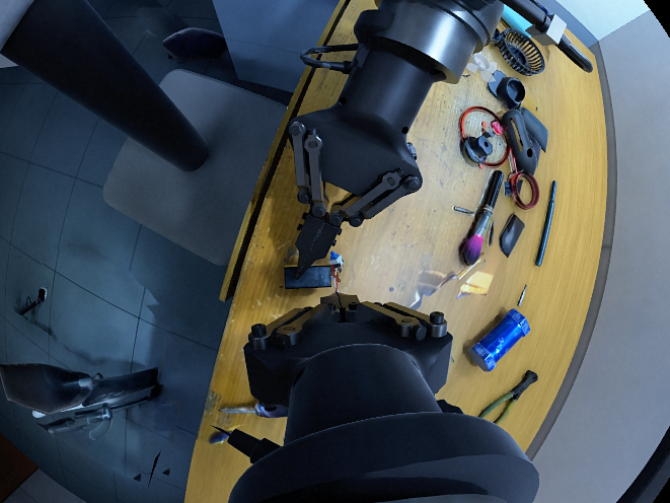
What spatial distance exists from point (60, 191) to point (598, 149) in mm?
1944

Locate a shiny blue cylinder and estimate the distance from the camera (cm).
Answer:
(490, 352), 25.6 cm

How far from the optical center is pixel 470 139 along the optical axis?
26.8 cm

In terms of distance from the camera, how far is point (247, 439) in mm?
66

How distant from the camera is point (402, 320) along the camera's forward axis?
0.400 feet

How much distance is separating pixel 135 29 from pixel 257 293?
5.872ft

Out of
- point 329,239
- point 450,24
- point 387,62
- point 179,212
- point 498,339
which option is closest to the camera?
point 450,24

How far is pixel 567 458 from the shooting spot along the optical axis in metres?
0.234

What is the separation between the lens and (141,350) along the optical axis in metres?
1.038

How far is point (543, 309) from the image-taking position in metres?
0.301

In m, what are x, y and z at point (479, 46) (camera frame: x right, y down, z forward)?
(0.086, -0.119, 0.122)

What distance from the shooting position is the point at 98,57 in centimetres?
24.1

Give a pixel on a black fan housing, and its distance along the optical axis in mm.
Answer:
(511,56), 264 mm

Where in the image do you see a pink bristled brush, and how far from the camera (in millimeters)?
(477,238), 269 millimeters

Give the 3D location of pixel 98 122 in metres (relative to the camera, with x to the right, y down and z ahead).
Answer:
(-1.157, -0.658, 0.976)

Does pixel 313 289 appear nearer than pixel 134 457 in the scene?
Yes

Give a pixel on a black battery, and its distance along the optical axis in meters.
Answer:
[317,273], 0.236 meters

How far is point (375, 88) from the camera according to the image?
0.457 ft

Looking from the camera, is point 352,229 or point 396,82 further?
point 352,229

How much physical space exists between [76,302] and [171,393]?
2.181ft

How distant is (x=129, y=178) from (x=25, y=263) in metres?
1.065
